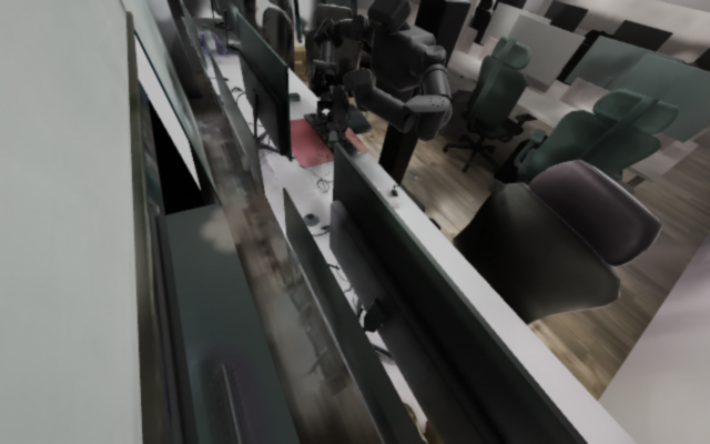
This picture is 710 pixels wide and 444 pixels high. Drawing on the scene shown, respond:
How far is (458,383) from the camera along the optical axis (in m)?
0.363

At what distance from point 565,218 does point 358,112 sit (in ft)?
6.213

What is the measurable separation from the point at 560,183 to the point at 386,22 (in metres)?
0.835

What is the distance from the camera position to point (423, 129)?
738 mm

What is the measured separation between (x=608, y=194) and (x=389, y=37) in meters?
0.940

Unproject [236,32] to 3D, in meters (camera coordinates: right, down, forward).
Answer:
(-0.917, -1.469, 1.757)

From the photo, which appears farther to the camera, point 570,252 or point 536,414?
point 570,252

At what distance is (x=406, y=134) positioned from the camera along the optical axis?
4.386 ft

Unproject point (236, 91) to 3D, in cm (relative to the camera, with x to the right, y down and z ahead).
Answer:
(-78.7, -86.8, 150.8)

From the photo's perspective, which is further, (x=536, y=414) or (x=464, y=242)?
(x=464, y=242)

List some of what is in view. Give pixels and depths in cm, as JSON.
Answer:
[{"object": "black monitor", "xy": [487, 407], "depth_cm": 33.9}, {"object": "black office chair", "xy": [569, 250], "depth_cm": 78.3}]

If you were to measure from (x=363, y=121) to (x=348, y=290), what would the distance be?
5.772 ft

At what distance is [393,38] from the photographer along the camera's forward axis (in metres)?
0.913

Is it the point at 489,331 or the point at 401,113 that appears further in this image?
the point at 401,113

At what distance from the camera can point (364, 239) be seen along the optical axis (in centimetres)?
51.1

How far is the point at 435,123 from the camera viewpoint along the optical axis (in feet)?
2.326

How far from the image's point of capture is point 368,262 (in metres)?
0.482

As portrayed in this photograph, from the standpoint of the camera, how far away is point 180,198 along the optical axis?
6.636ft
